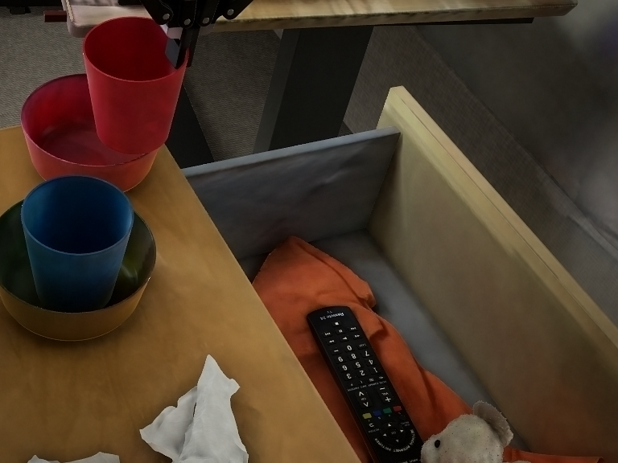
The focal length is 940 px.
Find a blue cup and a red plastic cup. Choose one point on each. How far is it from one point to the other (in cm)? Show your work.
Blue cup: at (63, 248), depth ~ 71.0 cm
Red plastic cup: at (133, 102), depth ~ 67.2 cm
Difference in the image plane ~ 12.0 cm
Depth difference = 71.0 - 67.2 = 3.8 cm
Straight-line distance = sqrt(difference in the image plane**2 + depth difference**2) = sqrt(12.0**2 + 3.8**2) = 12.6 cm
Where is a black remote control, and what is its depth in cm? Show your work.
Pixel: (360, 375)
Edges: (343, 398), (387, 376)
Apparent size = sqrt((387 - 343)**2 + (398 - 376)**2) = 49 px
Actual size ~ 5.1 cm
Distance = focal length * actual size / apparent size = 940 * 5.1 / 49 = 97.8 cm
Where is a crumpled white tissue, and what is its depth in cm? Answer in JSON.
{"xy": [216, 444], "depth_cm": 60.6}
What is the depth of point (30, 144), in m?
0.748
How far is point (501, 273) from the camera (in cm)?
91.6
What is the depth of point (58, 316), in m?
0.632
